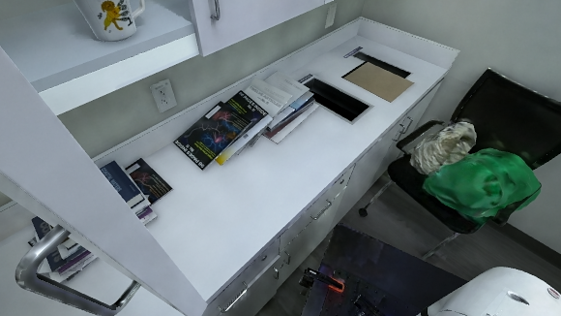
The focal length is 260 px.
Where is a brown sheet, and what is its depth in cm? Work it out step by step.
Pixel: (365, 79)
Endpoints: (351, 69), (403, 92)
Apparent size = √((403 - 351)² + (92 - 69)²) = 57 px
Physical size ≈ 29.2 cm
Depth = focal length · physical size / apparent size = 260 · 29.2 / 57 = 133.2 cm
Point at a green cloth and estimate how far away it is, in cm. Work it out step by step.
Pixel: (485, 173)
Endpoints: (471, 154), (493, 216)
Apparent size = √((493 - 471)² + (216 - 154)²) = 66 px
Physical size ≈ 28.8 cm
Depth = focal length · physical size / apparent size = 260 · 28.8 / 66 = 113.5 cm
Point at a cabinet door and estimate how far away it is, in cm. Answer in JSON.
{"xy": [373, 154], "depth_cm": 122.7}
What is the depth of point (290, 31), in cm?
124.4
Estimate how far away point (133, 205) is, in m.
0.84
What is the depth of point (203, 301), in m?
0.25
